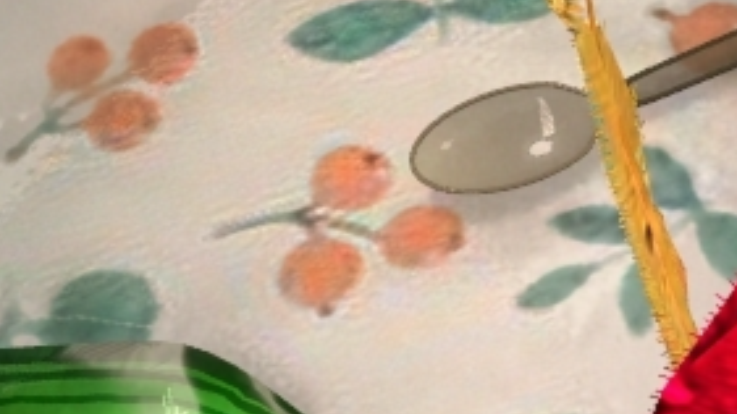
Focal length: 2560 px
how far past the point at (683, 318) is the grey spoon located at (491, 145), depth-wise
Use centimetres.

The grey spoon located at (491, 145) is farther by 18.2 centimetres.

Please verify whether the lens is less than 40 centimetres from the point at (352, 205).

no

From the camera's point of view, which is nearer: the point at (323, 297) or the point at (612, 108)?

The point at (612, 108) is closer to the camera.

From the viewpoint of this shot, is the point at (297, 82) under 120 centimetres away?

yes

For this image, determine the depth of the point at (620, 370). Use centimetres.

I'd estimate 57.7 centimetres.

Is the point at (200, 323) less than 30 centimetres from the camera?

no

